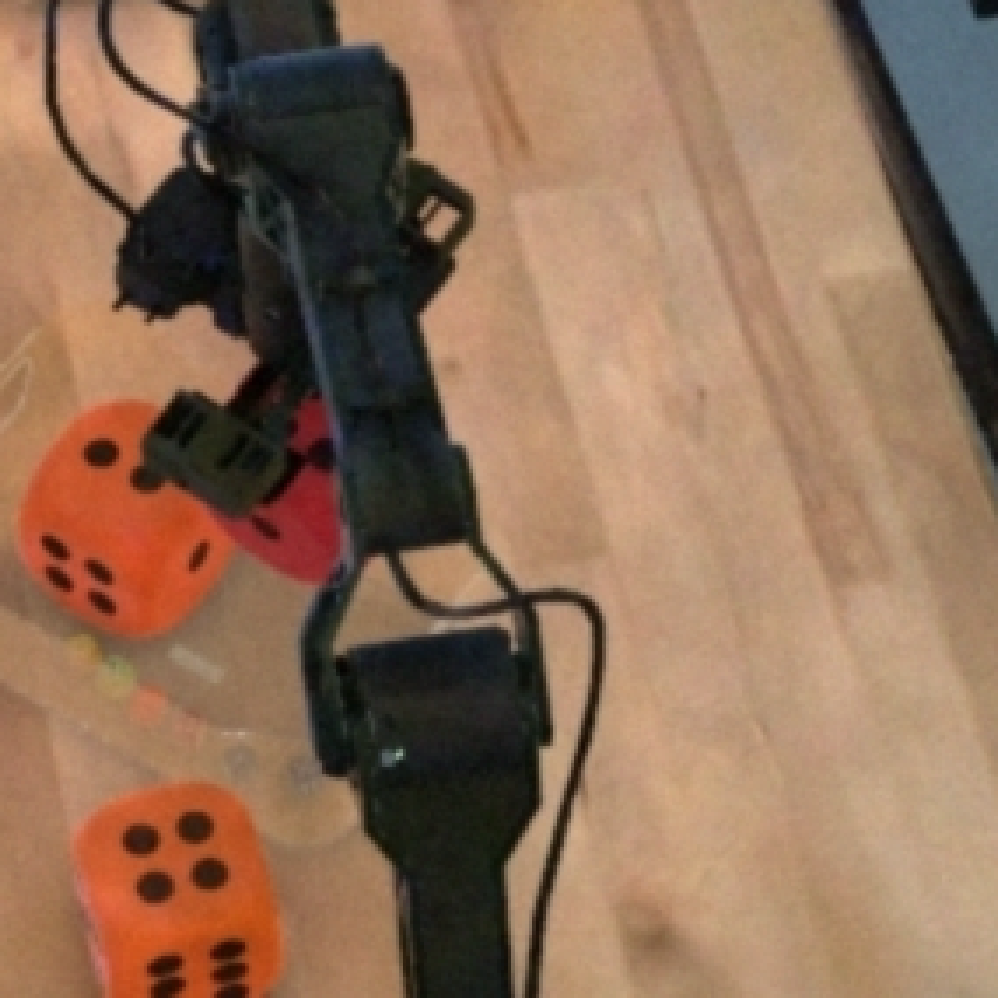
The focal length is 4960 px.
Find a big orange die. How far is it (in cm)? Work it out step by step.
Location: (176, 933)
Edge pixels: (80, 916), (269, 878)
Size in the image = sqrt((269 - 80)^2 + (916 - 878)^2) = 193 px
True size: about 8.9 cm
Distance = focal length * true size / size in the image = 4960 * 8.9 / 193 = 228.7 cm
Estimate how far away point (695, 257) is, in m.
2.477
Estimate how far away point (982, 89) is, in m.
3.628
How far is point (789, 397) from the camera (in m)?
2.420
